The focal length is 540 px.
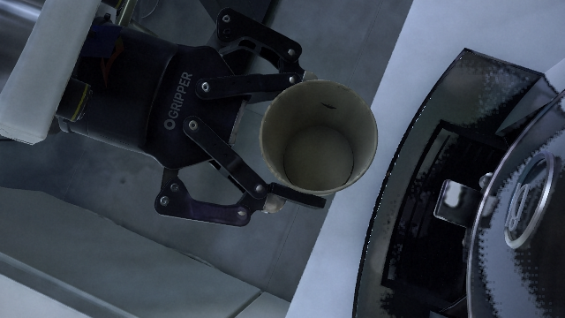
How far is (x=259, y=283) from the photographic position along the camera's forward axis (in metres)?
1.33

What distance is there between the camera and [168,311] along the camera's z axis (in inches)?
30.72

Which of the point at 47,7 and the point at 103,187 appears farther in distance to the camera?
the point at 103,187

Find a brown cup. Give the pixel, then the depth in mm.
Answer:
[309, 131], 385 mm

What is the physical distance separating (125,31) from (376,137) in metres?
0.16

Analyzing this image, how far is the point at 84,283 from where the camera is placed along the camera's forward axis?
0.75 metres

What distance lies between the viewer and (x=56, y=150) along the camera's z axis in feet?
4.73

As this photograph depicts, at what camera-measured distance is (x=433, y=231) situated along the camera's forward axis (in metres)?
0.43

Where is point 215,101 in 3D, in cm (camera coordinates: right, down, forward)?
(-4.3, -3.7, 34.2)

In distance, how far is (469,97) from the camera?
1.440ft

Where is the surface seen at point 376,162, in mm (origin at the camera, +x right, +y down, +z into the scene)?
(86, 4, 488)

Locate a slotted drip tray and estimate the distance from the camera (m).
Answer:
(439, 261), 0.427 m

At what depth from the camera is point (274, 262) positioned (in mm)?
1336

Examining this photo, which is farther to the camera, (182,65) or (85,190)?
(85,190)

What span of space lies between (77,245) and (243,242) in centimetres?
48.7

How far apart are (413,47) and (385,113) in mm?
67

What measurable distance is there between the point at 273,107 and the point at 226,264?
1072 mm

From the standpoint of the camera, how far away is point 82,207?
1415mm

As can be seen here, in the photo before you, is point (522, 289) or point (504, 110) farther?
point (504, 110)
